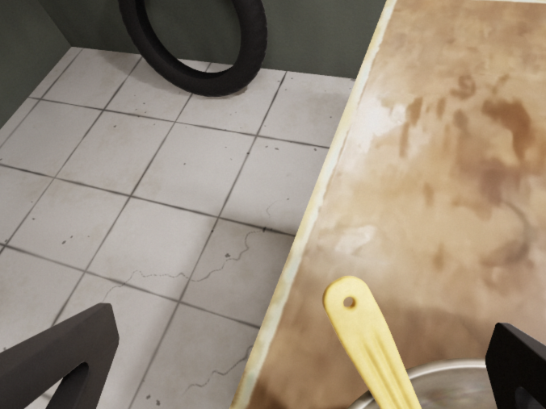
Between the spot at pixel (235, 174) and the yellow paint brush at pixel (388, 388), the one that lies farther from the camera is the spot at pixel (235, 174).
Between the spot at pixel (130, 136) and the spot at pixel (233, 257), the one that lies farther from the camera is the spot at pixel (130, 136).
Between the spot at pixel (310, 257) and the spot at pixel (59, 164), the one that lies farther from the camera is the spot at pixel (59, 164).
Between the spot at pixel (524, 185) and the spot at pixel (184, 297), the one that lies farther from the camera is the spot at pixel (184, 297).
